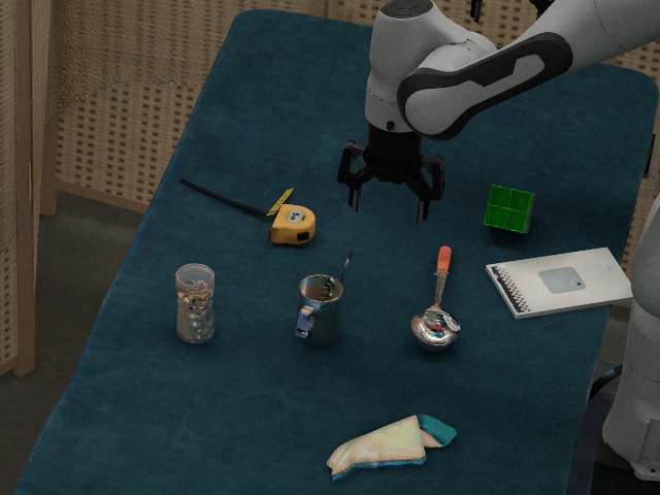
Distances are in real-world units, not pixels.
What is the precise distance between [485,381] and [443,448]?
163 mm

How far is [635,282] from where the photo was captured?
13.132 feet

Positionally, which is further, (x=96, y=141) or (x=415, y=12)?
(x=96, y=141)

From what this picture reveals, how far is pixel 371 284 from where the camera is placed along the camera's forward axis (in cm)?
453.6

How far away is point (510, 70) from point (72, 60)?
1.878m

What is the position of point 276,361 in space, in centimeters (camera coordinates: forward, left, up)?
(437.8, 7.5, -16.2)

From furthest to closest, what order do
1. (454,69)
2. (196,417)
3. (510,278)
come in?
(510,278) → (196,417) → (454,69)

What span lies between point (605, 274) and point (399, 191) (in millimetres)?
363

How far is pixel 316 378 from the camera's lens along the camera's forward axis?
14.273 ft

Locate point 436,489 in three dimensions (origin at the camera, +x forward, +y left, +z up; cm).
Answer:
(417.3, -14.4, -32.7)

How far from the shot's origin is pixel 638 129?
4901 mm

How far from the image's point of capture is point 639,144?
4.866 metres

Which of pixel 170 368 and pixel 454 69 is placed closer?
pixel 454 69

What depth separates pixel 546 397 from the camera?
4.345 metres

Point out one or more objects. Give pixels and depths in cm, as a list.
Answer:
- yellow tape measure (300, 228): 458.1 cm
- ladle (434, 320): 443.0 cm
- metal cup (324, 296): 443.7 cm
- white rectangular slab (571, 284): 454.9 cm
- green toy block (506, 215): 461.1 cm

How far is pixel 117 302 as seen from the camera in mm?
4467

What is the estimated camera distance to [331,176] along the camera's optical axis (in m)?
4.750

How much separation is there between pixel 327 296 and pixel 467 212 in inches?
14.01
